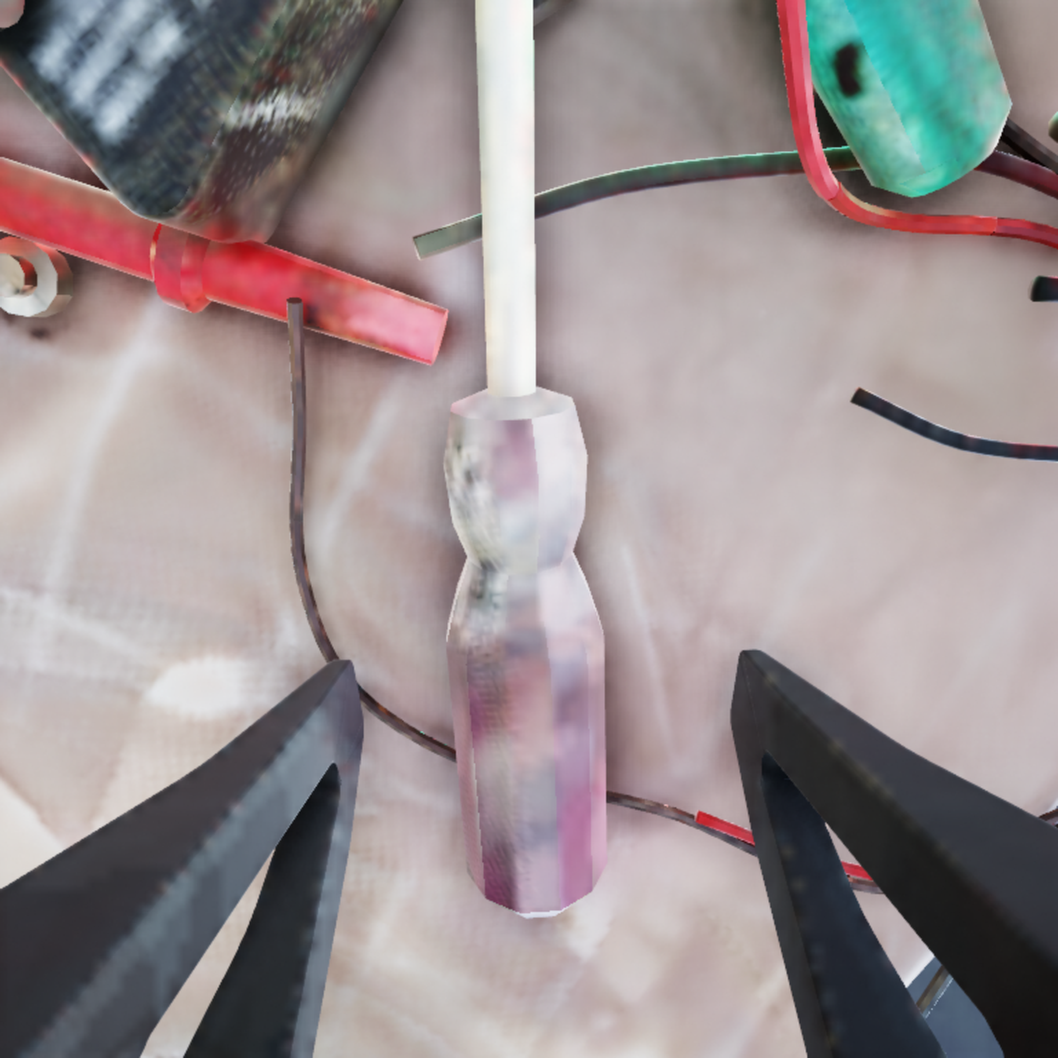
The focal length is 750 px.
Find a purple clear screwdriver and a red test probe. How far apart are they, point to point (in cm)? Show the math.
Purple clear screwdriver: at (536, 711), depth ≈ 10.0 cm
Red test probe: at (331, 312), depth ≈ 10.4 cm
Offset across the image ≈ 6.2 cm
Depth offset = 10.4 − 10.0 = 0.4 cm
Total distance = √(offset across the image² + depth offset²) = √(6.2² + 0.4²) = 6.2 cm
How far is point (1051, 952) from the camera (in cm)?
4.7
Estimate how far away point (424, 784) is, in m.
0.133
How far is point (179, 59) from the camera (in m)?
0.076
